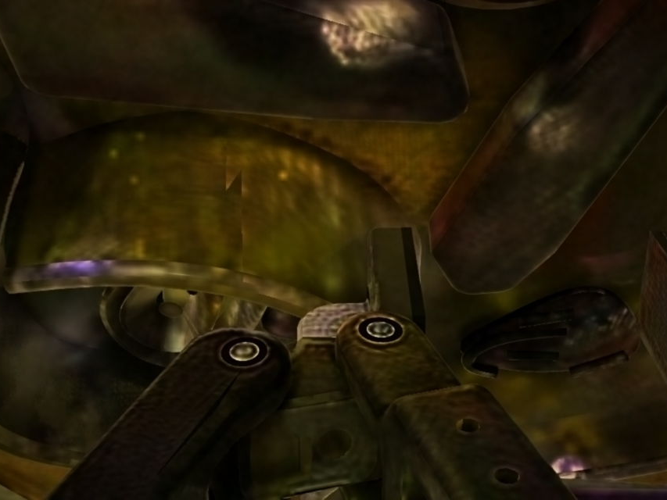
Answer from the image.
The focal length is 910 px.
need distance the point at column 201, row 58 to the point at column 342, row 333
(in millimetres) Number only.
57
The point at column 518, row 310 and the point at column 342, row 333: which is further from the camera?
point at column 518, row 310
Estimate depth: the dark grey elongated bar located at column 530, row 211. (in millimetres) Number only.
200
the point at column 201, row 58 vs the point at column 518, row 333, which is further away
point at column 518, row 333
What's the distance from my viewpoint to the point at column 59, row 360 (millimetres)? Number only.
244
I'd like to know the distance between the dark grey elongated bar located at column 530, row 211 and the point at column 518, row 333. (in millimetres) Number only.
65
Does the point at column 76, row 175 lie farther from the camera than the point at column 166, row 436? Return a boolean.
True
